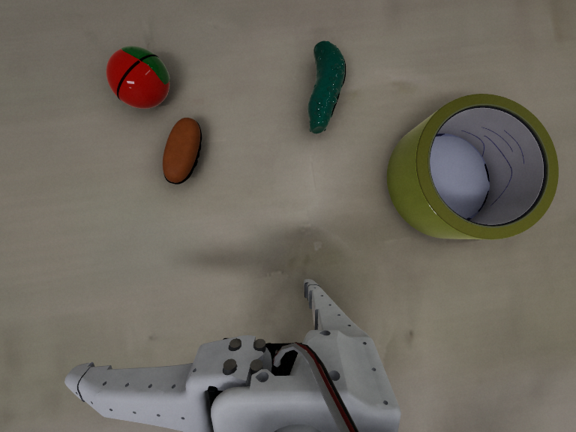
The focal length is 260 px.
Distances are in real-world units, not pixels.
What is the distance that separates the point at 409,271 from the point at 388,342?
0.059m

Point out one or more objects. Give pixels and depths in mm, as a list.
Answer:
- brown oval toy (175, 163): 182 mm
- yellow green tape roll (512, 180): 194 mm
- green cucumber (334, 74): 189 mm

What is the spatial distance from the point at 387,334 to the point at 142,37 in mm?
313

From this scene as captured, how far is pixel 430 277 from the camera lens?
209mm

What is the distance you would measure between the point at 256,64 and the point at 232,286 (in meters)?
0.183

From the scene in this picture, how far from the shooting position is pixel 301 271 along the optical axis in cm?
20.4

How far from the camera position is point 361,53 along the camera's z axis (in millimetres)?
220

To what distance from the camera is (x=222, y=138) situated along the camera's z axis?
0.683 feet

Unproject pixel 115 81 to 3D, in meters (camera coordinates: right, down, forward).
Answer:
(-0.118, -0.092, 0.174)

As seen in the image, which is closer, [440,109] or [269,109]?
[440,109]

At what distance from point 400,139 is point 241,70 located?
14.4cm

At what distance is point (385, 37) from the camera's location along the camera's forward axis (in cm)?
22.2

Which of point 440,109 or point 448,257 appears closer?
point 440,109

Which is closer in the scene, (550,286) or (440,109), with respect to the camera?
(440,109)

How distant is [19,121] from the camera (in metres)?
0.201

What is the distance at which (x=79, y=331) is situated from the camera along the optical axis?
19.2 cm

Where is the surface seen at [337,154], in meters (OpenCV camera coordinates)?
(0.041, -0.051, 0.212)

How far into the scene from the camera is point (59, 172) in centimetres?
19.9
